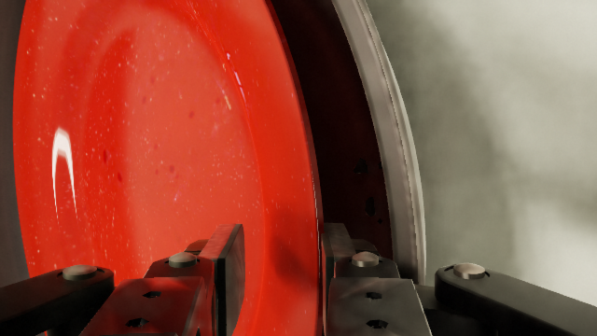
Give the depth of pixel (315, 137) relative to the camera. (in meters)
0.189 m
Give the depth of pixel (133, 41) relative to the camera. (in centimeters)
23.1 cm
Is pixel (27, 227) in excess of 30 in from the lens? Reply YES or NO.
NO
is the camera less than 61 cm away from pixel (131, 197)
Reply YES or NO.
YES
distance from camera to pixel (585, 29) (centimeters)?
13.6 cm
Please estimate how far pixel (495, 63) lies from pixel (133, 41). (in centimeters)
15.7 cm
